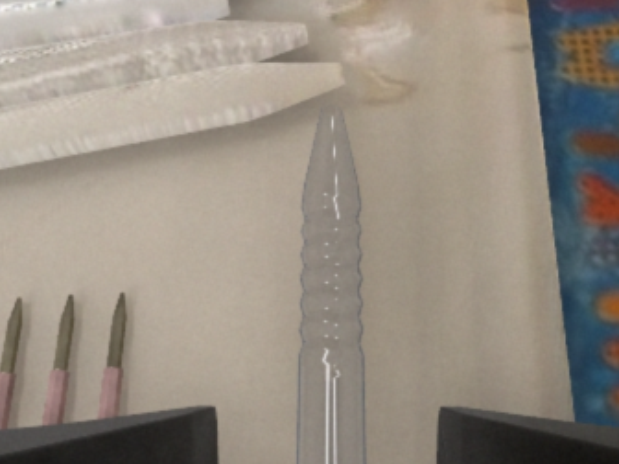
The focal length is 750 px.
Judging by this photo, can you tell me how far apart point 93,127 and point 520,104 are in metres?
0.068

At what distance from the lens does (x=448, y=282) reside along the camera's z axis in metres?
0.114

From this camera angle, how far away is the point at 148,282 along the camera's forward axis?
12.0 centimetres

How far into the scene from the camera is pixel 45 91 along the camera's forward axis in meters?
0.127

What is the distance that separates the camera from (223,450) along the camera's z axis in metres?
0.109

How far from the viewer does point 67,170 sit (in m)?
0.128

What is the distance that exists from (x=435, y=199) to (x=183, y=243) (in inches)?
1.64

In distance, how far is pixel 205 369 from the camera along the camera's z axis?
114mm

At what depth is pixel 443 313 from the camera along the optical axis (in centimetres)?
11.3

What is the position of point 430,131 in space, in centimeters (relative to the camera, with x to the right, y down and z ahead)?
(2.1, -1.7, 12.6)

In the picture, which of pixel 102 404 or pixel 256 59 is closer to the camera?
pixel 102 404

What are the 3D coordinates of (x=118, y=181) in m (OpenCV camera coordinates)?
(-0.032, -0.009, 0.127)

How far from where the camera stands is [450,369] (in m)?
0.109

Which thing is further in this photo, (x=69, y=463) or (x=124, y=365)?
(x=124, y=365)

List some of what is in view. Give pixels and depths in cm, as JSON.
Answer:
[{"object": "thin pink stick", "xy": [118, 328], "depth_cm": 11.4}, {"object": "clear tube", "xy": [338, 234], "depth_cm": 11.2}]

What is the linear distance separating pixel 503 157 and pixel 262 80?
41 mm

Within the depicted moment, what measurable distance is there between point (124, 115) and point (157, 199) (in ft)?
0.049
